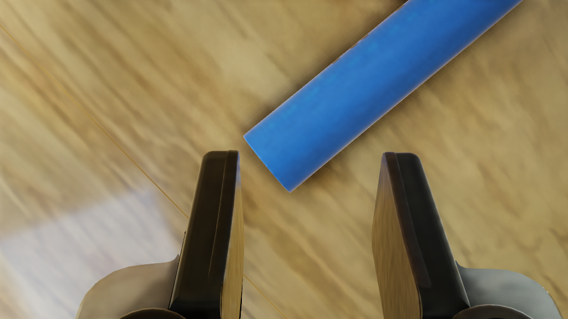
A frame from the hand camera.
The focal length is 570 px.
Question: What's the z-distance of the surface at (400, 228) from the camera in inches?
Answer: The image puts the surface at (400, 228) at a depth of 3.2 in.

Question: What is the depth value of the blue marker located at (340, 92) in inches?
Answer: The depth of the blue marker located at (340, 92) is 5.1 in.

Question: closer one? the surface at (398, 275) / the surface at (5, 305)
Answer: Looking at the surface at (398, 275) and the surface at (5, 305), what sits nearer the lens is the surface at (398, 275).

